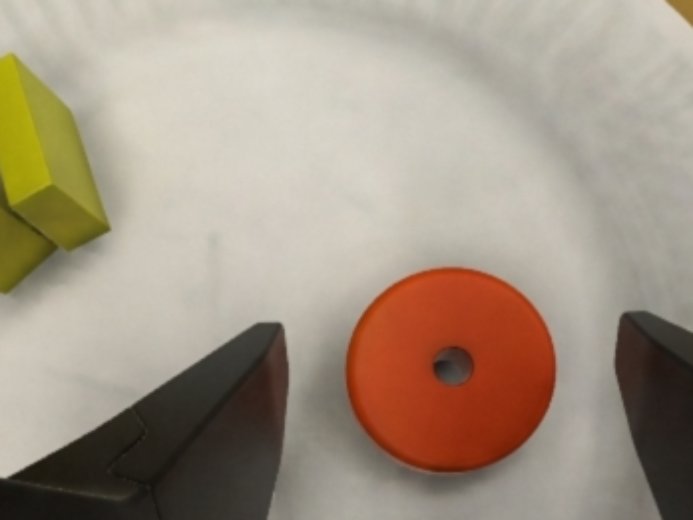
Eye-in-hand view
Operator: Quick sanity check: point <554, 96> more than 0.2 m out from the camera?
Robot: No.
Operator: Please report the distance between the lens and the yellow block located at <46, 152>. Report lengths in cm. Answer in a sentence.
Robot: Along the camera's viewing axis, the yellow block located at <46, 152> is 12.6 cm out.
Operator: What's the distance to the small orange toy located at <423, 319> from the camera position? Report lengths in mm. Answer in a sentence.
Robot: The depth of the small orange toy located at <423, 319> is 127 mm.
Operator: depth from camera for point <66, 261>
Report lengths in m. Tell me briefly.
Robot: The range from the camera to point <66, 261> is 0.147 m.
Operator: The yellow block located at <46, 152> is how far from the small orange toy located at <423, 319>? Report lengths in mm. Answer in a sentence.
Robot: The small orange toy located at <423, 319> and the yellow block located at <46, 152> are 74 mm apart.
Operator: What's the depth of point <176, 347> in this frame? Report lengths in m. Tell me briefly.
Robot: Point <176, 347> lies at roughly 0.140 m from the camera.
